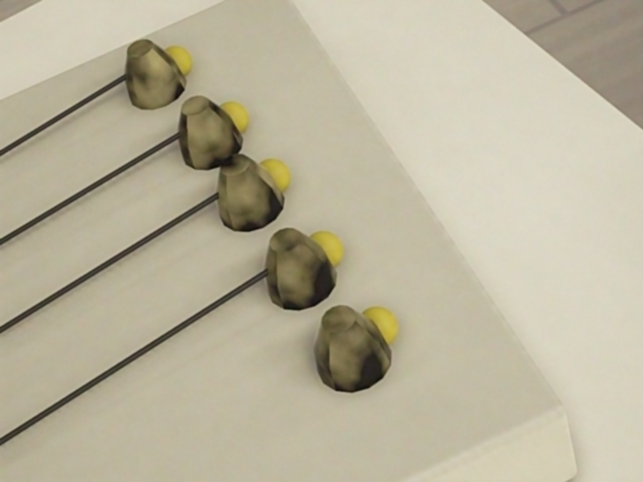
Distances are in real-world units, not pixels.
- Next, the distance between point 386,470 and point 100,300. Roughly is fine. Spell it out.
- Ten centimetres
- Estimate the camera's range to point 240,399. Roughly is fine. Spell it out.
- Thirty-two centimetres
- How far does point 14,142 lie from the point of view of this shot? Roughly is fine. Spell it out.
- Thirty-nine centimetres
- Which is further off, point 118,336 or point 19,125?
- Point 19,125
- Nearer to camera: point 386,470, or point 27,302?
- Point 386,470
